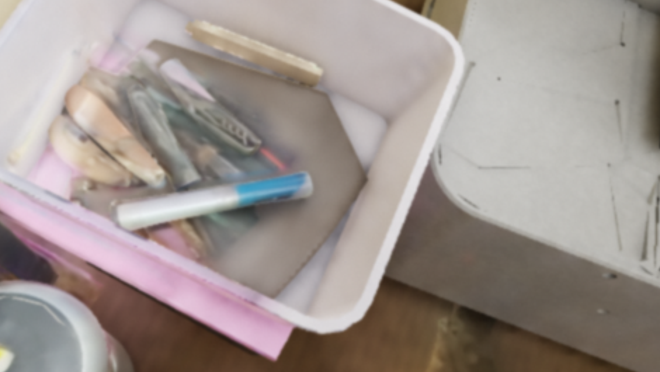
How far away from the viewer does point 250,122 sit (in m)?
0.46

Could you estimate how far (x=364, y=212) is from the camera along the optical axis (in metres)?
0.43

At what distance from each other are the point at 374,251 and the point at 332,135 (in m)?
0.16

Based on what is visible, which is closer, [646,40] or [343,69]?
[343,69]

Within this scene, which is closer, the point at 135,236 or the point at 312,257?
the point at 135,236

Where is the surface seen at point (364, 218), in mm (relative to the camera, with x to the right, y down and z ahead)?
(26, 26, 421)

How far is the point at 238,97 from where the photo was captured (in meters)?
0.47

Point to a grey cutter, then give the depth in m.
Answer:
(188, 93), 0.442 m

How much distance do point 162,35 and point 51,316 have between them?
0.30 metres

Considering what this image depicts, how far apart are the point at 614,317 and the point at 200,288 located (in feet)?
1.22

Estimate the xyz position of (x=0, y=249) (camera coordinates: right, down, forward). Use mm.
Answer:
(-272, 51, 391)

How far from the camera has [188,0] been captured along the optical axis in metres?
0.50

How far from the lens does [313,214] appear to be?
436 mm

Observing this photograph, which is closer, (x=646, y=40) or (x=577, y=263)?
(x=577, y=263)

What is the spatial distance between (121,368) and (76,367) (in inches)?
5.06

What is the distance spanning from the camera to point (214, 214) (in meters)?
0.41

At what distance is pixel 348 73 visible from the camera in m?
0.50

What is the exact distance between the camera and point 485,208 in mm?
414
